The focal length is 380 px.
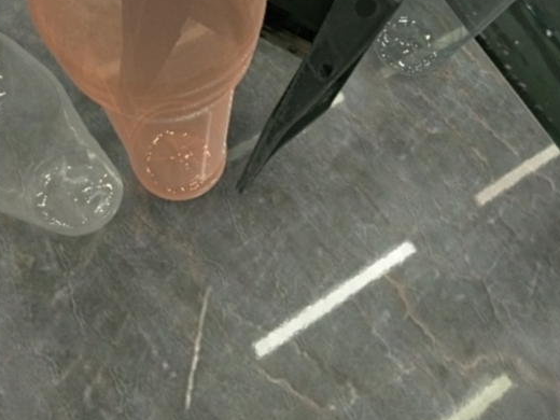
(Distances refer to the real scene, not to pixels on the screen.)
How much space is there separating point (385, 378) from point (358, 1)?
0.220 m

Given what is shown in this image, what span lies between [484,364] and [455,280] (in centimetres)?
5.4

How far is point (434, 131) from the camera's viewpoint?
0.987 ft

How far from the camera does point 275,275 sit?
25.6 cm

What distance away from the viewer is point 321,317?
25.7 centimetres

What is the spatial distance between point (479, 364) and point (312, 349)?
0.111 m

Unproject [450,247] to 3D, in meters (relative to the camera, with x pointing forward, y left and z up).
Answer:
(0.285, -0.118, -0.024)

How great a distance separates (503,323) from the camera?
28.1 centimetres

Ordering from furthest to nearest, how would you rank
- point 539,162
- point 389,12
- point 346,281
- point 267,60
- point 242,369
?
point 539,162, point 267,60, point 346,281, point 242,369, point 389,12

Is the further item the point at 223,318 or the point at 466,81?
the point at 466,81

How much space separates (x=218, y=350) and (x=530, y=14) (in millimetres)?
379

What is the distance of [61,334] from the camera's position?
22.4cm

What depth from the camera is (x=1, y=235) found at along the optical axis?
22.6 cm

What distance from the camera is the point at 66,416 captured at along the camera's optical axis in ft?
0.715

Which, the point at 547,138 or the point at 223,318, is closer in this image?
the point at 223,318

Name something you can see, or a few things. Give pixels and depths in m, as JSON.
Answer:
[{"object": "clear empty bottle", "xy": [7, 138], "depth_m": 0.108}]

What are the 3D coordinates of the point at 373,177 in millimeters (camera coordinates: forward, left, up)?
(283, -66, 25)

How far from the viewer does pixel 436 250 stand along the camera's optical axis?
0.282 meters
